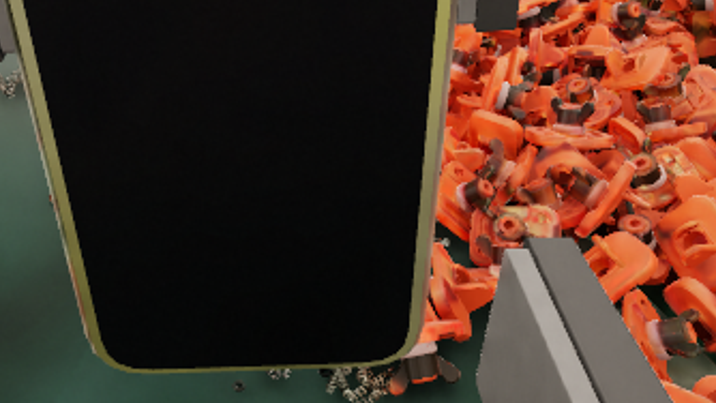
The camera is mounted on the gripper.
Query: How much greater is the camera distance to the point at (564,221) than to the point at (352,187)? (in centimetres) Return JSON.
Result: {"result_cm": 20.1}
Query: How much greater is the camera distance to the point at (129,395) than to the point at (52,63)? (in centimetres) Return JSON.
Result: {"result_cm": 14.8}
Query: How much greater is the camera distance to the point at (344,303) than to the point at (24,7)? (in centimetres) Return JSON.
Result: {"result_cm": 4.7}
